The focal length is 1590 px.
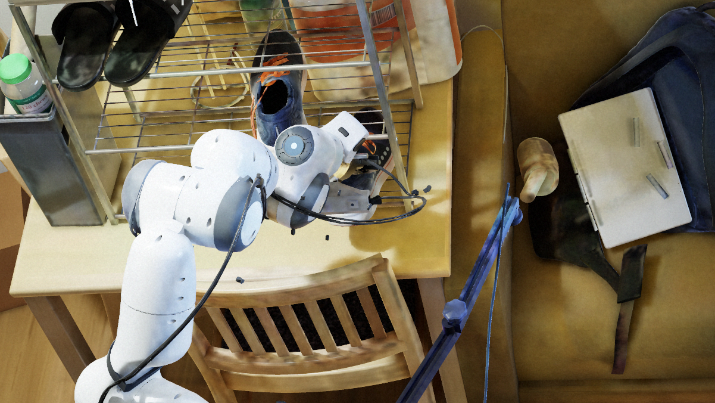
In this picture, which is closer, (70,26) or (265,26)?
(70,26)

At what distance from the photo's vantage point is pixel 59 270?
3196 mm

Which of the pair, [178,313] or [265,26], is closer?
[178,313]

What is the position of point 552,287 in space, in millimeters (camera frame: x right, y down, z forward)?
(411, 181, 3347)

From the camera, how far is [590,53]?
3.421 meters

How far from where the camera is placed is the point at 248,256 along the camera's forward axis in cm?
313.4

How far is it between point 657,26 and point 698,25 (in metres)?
0.089

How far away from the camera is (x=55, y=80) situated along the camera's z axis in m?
2.938

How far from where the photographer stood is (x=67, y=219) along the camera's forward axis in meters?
3.245

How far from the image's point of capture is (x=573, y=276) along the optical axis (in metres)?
3.351

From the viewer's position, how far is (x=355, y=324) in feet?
10.994

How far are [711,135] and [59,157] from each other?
1292 mm

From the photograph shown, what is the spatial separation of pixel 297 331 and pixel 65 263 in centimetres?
49.7

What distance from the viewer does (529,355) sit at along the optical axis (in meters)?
3.342

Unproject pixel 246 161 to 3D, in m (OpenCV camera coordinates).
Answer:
(-0.170, -0.061, 2.426)

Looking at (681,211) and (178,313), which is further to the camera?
(681,211)

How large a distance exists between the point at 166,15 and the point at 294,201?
0.462m

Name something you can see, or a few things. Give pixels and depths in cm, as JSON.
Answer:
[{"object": "flat rectangular slab", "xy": [639, 179], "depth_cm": 334.8}]
